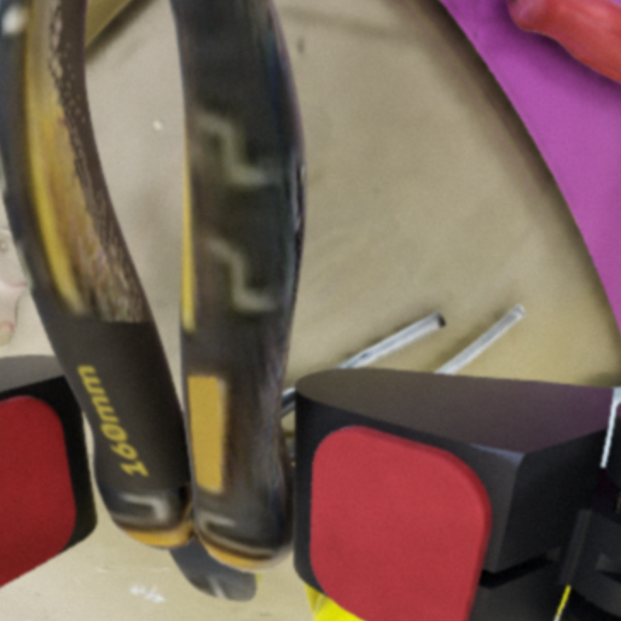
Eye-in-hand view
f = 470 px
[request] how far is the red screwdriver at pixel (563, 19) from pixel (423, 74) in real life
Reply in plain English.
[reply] Best guess: 2.4 inches.
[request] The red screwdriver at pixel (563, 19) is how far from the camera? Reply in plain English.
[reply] Maybe 4.4 inches.
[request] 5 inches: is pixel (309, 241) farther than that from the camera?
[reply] Yes
